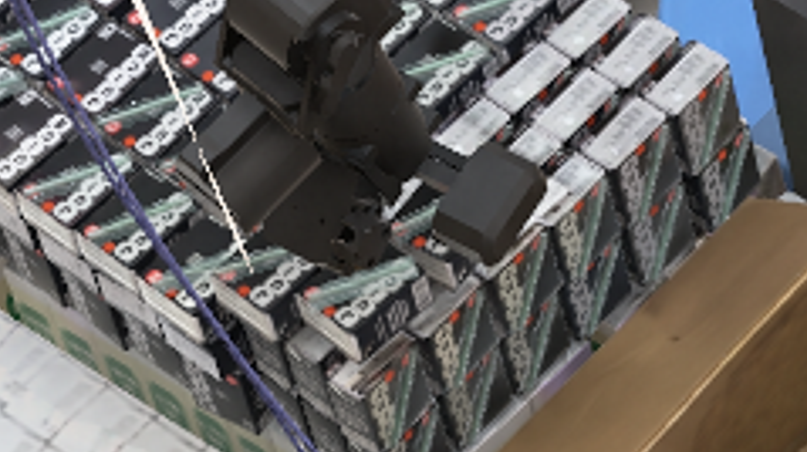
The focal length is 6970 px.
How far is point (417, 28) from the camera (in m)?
4.14
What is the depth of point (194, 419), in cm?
420.5
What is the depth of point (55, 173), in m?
4.10
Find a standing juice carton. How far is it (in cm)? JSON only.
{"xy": [707, 119], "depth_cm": 410.7}
